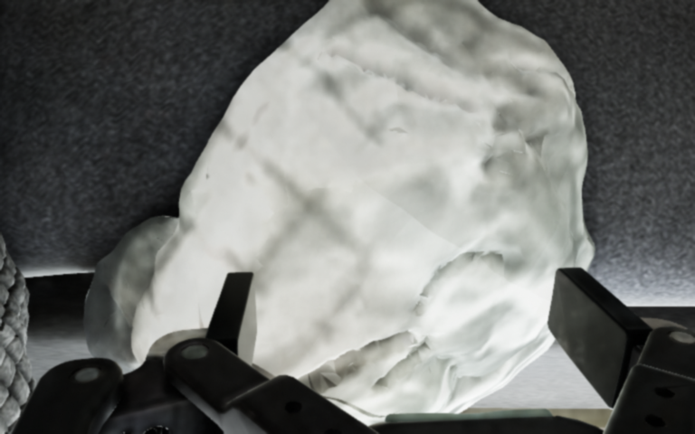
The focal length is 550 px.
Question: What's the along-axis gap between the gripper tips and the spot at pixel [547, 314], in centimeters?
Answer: about 5.4 cm

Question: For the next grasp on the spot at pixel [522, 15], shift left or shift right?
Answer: right

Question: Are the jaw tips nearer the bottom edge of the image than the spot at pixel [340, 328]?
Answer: no

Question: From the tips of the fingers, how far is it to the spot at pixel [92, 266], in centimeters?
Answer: about 17.5 cm

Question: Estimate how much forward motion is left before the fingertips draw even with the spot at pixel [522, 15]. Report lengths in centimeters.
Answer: about 10.4 cm

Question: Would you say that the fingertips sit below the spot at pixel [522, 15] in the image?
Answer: yes

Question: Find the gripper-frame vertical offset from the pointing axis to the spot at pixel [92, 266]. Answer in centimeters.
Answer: 3.9 cm down

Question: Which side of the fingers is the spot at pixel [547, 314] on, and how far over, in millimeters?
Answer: 76 mm right

